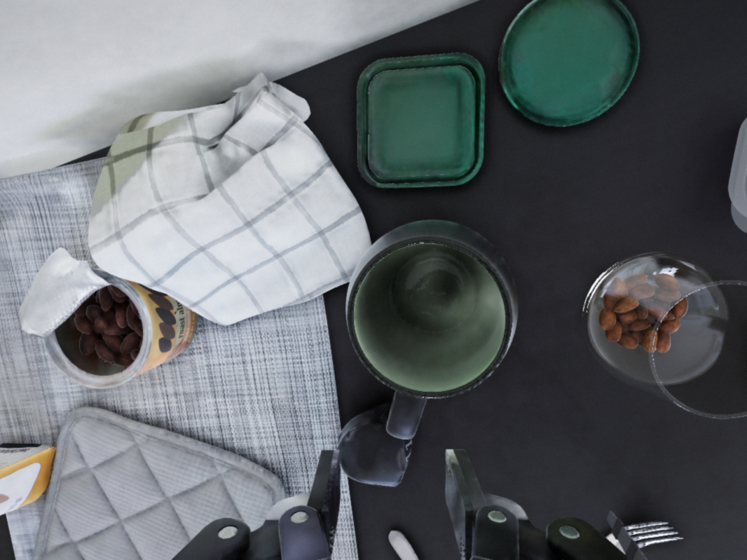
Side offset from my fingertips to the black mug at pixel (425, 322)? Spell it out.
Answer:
twenty-nine millimetres right
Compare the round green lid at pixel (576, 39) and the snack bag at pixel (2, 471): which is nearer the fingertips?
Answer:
the round green lid
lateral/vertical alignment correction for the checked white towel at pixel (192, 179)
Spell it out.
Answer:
one hundred twenty-eight millimetres left; one hundred twenty millimetres up
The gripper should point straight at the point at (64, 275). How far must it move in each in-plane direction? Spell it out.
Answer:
two hundred eighteen millimetres left; fifty-seven millimetres up
